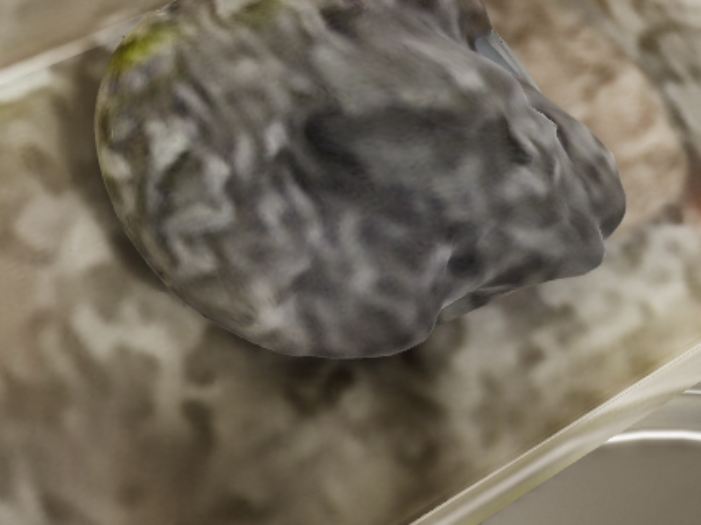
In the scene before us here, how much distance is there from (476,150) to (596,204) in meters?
0.03

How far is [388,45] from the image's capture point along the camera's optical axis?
0.14 m

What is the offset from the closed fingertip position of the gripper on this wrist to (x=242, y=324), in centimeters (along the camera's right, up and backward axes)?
(-1.1, 0.3, -3.4)

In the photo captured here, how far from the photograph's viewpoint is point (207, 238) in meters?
0.14

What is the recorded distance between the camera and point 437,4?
0.16 metres

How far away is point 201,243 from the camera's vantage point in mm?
140

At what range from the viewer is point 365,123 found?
13.5 cm

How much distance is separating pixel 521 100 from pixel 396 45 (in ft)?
0.08

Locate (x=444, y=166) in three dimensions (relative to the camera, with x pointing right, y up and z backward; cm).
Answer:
(1.4, 1.4, -12.7)

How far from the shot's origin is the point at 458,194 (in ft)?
0.41

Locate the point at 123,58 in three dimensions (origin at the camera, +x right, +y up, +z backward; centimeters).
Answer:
(-3.8, 3.4, -14.0)

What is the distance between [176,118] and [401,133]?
0.04 m

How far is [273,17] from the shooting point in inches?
5.99

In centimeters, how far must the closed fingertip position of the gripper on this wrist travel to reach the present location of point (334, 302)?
3.5

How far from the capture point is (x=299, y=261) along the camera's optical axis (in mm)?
132

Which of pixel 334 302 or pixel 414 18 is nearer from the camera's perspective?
pixel 334 302

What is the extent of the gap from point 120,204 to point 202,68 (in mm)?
27

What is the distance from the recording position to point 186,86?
14.0 centimetres

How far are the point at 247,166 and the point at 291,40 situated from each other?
0.03 m

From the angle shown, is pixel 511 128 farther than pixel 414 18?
No

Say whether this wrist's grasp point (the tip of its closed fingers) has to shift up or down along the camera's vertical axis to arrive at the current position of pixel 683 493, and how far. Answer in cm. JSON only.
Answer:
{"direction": "down", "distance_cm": 4.5}

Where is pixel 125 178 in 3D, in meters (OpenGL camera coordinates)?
(-0.036, 0.014, -0.137)

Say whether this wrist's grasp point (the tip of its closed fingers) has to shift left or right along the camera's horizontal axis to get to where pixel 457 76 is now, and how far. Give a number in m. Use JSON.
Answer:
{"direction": "right", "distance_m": 0.022}

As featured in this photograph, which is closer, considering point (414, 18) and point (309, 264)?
point (309, 264)
